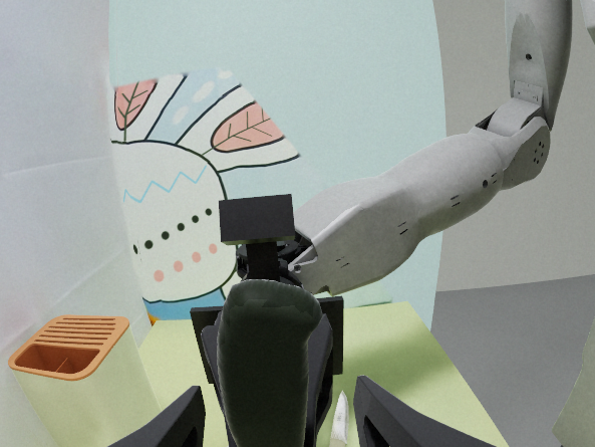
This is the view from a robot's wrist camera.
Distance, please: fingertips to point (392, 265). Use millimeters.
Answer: 250 mm
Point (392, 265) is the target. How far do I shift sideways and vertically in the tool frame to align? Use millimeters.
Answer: right by 122 mm, down by 39 mm
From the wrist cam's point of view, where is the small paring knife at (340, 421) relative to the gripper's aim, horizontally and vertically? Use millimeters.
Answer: right by 92 mm, down by 297 mm
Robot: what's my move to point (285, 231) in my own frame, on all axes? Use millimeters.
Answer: right by 6 mm, up by 34 mm, forward by 90 mm
